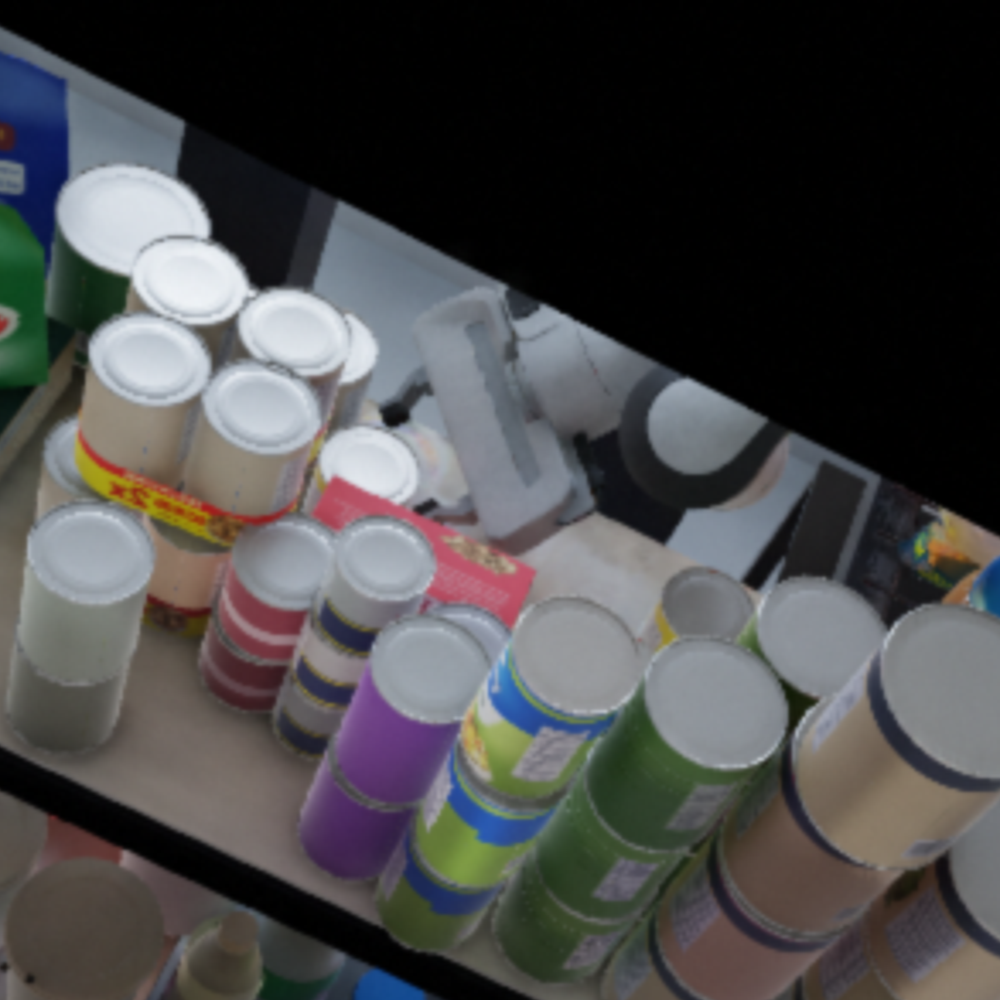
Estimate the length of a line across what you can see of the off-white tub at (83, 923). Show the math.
Actual size ≈ 12.9 cm
Edge pixels: (3, 933), (163, 933)
Size in pixels = 163 - 3 = 160 px
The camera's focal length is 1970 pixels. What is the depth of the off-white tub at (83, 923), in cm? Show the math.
Depth = focal length × actual size / size in pixels = 1970 × 12.9 / 160 = 158.8 cm
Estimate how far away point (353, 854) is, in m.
1.303
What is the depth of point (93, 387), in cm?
122.7
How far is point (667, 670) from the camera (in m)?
1.095
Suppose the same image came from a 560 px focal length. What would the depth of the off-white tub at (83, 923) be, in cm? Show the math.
Depth = focal length × actual size / size in pixels = 560 × 12.9 / 160 = 45.1 cm
